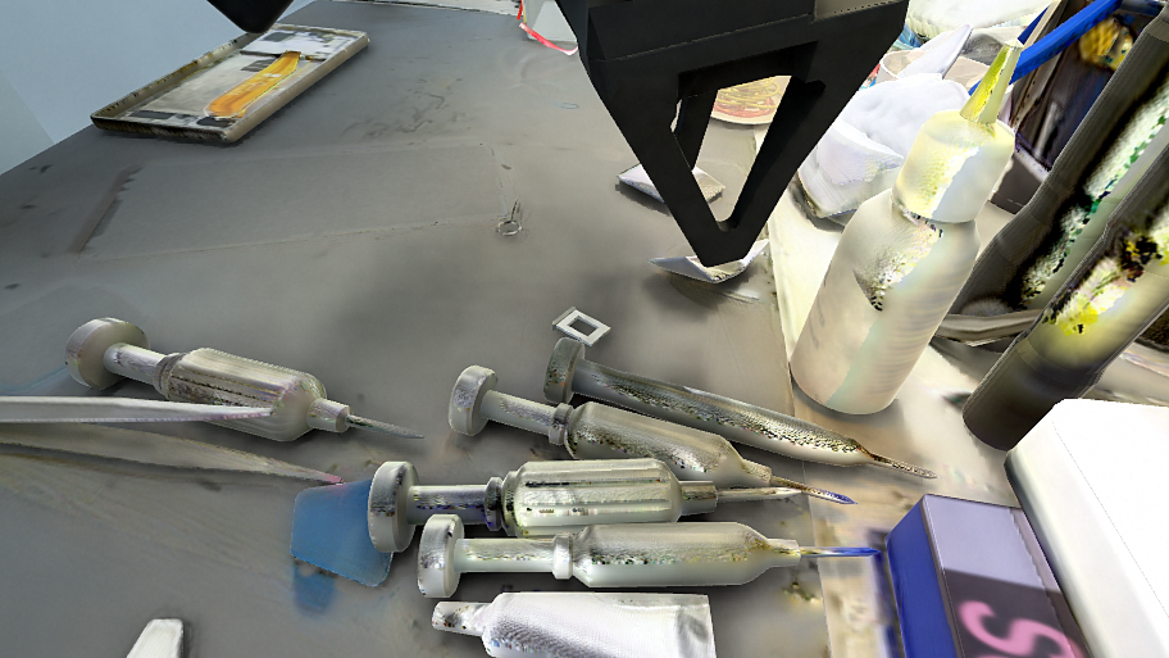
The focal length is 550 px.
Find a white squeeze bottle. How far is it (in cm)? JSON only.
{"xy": [894, 323], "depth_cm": 15.1}
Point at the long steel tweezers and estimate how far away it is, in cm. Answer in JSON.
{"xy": [46, 420], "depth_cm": 14.1}
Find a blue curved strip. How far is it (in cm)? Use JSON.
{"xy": [1064, 36], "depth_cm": 21.6}
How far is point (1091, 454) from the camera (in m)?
0.115
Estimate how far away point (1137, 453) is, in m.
0.116
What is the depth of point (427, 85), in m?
0.345
